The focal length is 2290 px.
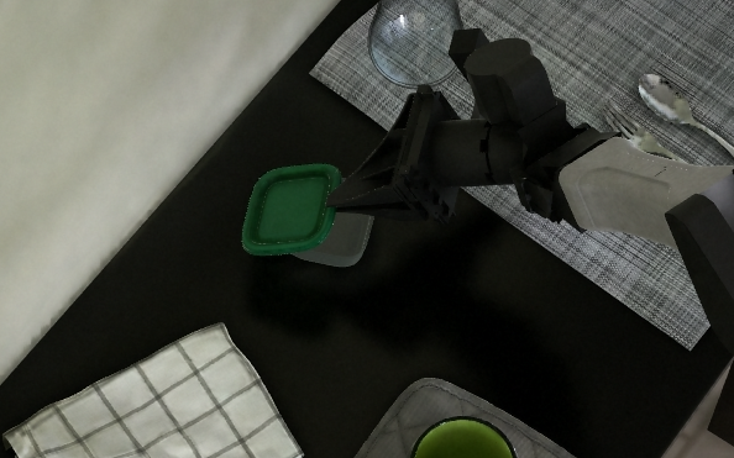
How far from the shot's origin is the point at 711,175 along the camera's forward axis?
1670 mm

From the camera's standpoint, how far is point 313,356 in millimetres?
2015

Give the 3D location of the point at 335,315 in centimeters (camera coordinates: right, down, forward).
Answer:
(-2.8, 7.7, 203.5)

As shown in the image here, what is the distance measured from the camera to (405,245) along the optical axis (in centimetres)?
207.0

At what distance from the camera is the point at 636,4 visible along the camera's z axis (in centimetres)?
219.8

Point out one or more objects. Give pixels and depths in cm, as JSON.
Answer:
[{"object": "silver fork", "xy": [649, 145], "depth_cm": 211.8}, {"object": "white checked towel", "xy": [147, 422], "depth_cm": 196.6}, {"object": "silver spoon", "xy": [653, 84], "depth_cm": 214.2}]

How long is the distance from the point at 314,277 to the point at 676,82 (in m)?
0.397

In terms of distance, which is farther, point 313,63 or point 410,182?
point 313,63

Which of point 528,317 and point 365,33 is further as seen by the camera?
point 365,33

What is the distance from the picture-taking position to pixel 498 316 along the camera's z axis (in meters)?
2.037

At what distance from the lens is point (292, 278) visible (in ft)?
6.731

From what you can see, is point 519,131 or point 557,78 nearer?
point 519,131

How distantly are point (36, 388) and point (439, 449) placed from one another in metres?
0.358

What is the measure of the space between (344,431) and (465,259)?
201 mm

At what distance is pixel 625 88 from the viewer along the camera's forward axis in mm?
2152

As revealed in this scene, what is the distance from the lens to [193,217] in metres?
2.080

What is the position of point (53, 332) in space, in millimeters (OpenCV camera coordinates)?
(-276, 91, 2022)

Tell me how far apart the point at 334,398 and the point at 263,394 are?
64 millimetres
